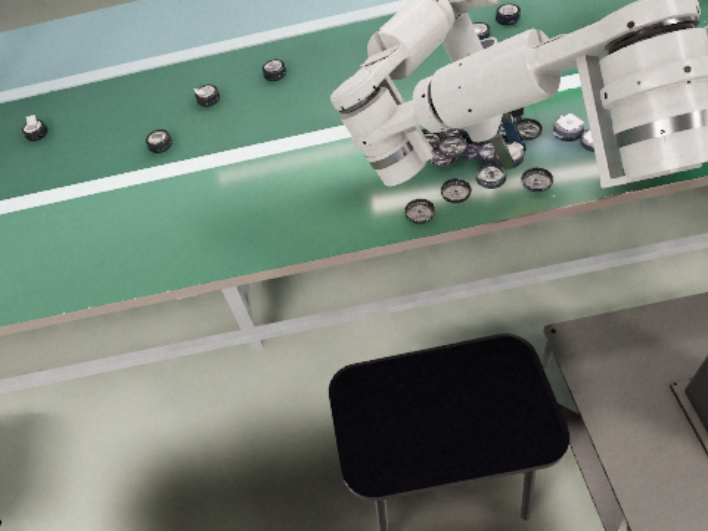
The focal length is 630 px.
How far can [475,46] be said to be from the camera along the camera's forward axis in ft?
3.264

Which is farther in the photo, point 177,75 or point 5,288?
point 177,75

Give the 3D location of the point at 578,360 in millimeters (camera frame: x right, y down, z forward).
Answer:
(500, 212, 1448)

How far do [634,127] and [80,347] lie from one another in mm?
1821

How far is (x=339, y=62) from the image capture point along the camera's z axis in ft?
4.841

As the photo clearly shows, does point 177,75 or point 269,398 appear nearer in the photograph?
point 177,75

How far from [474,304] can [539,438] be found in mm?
747

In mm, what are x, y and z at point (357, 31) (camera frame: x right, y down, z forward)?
(8, -568, 1542)

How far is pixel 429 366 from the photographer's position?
1.298 m

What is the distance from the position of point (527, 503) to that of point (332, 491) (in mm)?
476

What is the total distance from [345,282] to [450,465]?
0.912 meters

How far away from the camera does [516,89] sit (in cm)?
66.6

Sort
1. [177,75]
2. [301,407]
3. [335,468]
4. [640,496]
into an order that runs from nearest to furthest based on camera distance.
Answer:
[640,496] < [177,75] < [335,468] < [301,407]

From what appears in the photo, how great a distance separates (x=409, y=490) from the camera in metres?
1.164

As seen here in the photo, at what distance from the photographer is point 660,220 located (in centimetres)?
201.7

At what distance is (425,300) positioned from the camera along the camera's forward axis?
1.779m

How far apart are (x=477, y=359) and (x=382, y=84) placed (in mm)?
664

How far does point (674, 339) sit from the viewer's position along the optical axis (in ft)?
4.771

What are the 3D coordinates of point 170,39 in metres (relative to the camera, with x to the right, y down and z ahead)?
(-0.478, -0.589, 1.620)

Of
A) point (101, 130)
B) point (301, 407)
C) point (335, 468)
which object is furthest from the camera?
point (301, 407)

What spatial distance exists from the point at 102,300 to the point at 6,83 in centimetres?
83.9

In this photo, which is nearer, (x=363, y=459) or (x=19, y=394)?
(x=363, y=459)

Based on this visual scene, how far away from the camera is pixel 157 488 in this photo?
1664 millimetres
